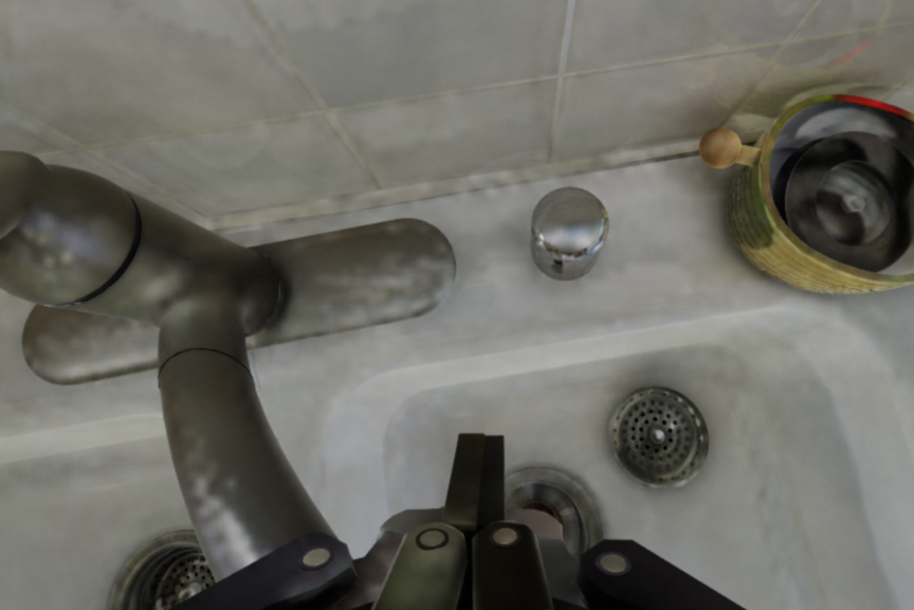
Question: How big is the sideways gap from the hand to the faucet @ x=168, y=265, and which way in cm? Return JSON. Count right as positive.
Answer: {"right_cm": -12.9}

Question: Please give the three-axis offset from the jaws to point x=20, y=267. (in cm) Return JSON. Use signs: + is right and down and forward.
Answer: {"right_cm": -14.9, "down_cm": -4.5, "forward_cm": 4.4}

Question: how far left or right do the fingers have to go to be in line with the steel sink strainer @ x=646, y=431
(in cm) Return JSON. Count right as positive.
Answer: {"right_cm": 13.1}

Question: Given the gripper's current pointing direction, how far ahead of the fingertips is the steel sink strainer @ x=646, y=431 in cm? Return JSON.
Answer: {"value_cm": 35.4}

